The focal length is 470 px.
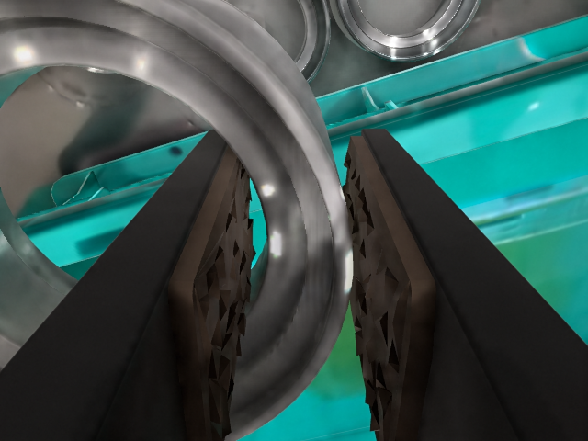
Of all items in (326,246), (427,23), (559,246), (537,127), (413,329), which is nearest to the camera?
(413,329)

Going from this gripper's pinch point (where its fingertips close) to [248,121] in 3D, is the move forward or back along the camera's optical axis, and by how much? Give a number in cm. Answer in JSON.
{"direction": "back", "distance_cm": 2.1}

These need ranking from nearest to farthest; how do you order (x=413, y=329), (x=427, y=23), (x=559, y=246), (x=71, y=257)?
(x=413, y=329), (x=71, y=257), (x=427, y=23), (x=559, y=246)

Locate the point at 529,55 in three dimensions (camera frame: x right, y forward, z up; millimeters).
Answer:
(130, 257, 91)

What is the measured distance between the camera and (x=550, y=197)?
1.011 feet

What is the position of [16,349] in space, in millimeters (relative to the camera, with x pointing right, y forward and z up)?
(-46, 78, -21)

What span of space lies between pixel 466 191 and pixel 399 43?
11.0 cm

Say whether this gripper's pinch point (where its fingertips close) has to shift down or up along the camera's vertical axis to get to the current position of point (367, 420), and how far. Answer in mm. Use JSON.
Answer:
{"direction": "down", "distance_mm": 172}

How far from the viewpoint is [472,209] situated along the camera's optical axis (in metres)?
0.311

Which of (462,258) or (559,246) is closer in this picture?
(462,258)

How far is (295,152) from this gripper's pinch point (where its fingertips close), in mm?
25

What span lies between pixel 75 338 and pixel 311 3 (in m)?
0.242

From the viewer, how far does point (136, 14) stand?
0.169 feet

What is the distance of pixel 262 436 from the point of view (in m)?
0.403

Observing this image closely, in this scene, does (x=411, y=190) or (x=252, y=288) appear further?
(x=252, y=288)

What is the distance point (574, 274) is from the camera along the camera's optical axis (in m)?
0.333

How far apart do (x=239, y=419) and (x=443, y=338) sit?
5.0 cm

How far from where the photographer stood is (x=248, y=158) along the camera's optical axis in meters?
0.064

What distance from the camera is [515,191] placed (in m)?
0.306

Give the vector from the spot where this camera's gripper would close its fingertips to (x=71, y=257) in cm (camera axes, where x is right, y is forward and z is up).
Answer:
(-8.7, 9.8, -1.7)

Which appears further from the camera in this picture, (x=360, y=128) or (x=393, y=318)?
(x=360, y=128)

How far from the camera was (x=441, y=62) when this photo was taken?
0.852 feet

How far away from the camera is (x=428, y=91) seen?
0.263 metres

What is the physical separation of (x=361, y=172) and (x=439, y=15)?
22.2 centimetres

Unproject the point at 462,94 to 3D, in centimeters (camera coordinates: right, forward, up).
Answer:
(5.7, 15.8, 4.3)

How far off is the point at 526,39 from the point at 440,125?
0.140 meters
